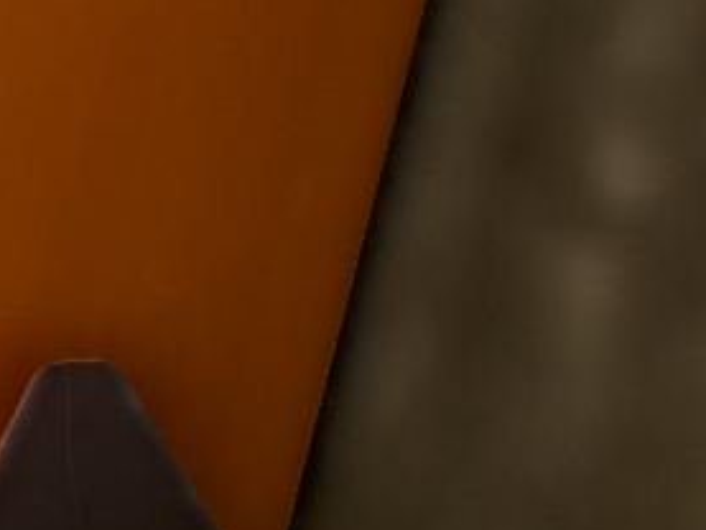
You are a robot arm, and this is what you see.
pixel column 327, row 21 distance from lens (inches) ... 5.2
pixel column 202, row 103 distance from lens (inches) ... 4.8
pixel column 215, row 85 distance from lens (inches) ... 4.8
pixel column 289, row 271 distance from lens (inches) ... 5.3
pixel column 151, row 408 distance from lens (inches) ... 4.9
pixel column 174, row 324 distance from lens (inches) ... 4.9
